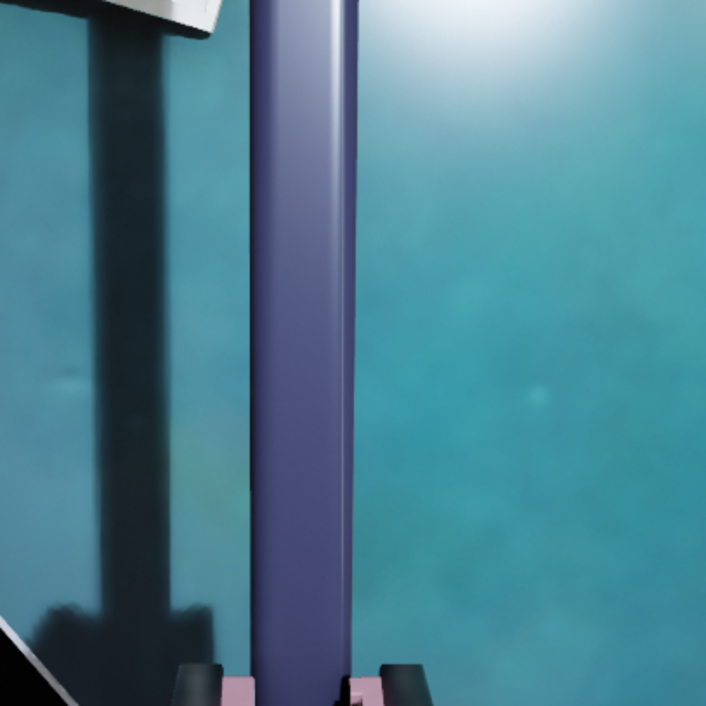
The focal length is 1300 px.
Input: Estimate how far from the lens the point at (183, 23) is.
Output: Roughly 8.3 inches
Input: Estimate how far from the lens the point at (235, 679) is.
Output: Roughly 4.9 inches
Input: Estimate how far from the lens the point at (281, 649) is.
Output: Roughly 5.0 inches
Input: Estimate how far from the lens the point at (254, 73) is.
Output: Roughly 4.6 inches
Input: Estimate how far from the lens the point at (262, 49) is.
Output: Roughly 4.6 inches
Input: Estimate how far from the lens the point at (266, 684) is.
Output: Roughly 5.0 inches
